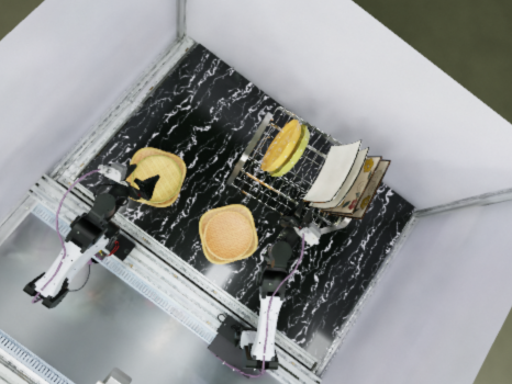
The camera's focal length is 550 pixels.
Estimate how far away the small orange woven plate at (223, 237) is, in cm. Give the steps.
Physical size ≈ 18.3 cm
Edge pixels: (203, 235), (253, 235)
Size in pixels = 253 − 203 = 50 px
Depth = focal length × physical size ÷ size in pixels = 550 × 18.3 ÷ 50 = 201.3 cm
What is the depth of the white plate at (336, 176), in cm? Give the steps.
Physical size ≈ 21.9 cm
Edge pixels: (316, 202), (349, 143)
Size in pixels = √((349 − 316)² + (202 − 143)²) = 68 px
Depth = focal length × physical size ÷ size in pixels = 550 × 21.9 ÷ 68 = 177.1 cm
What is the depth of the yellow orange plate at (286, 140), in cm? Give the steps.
Physical size ≈ 18.6 cm
Edge pixels: (265, 170), (298, 121)
Size in pixels = √((298 − 265)² + (170 − 121)²) = 59 px
Depth = focal length × physical size ÷ size in pixels = 550 × 18.6 ÷ 59 = 173.4 cm
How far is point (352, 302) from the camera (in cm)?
211.6
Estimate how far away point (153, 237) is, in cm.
200.5
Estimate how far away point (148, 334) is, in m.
1.924
